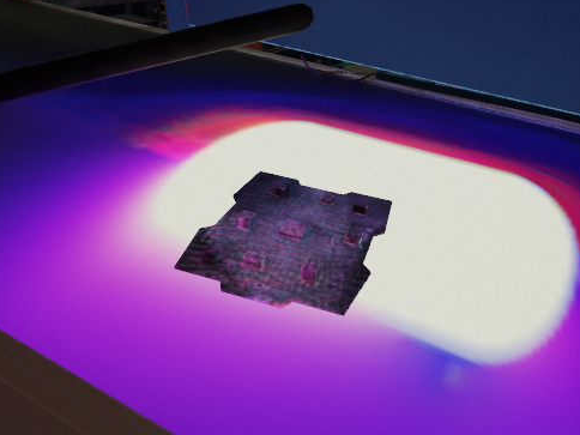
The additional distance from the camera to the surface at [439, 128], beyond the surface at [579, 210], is 122 mm.
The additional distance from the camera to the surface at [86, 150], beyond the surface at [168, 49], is 77 mm.
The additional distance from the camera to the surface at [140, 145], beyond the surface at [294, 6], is 91 mm.
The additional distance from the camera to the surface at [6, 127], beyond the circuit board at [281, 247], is 126 mm.
